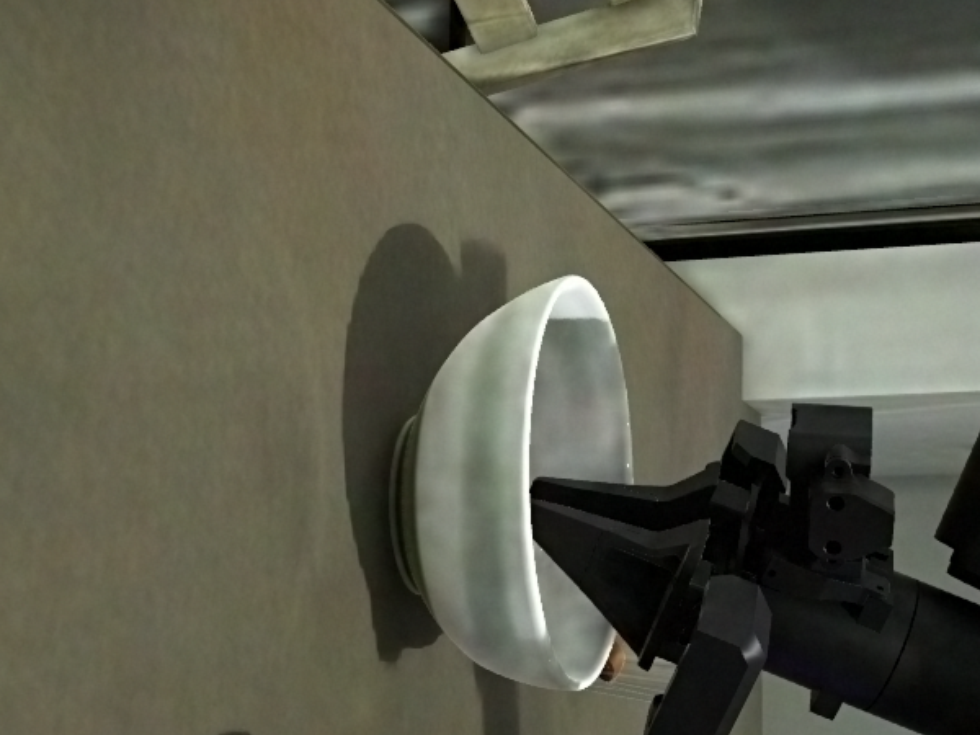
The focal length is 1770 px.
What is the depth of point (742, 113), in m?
1.42
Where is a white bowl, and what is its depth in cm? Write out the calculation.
Location: (497, 405)
Edge pixels: (488, 669), (533, 289)
Size in the image = √((533 - 488)² + (669 - 289)²) = 383 px
Real size ≈ 14.6 cm
Depth = focal length × real size / size in the image = 1770 × 14.6 / 383 = 67.5 cm
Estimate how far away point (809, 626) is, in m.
0.69
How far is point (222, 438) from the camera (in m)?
0.57
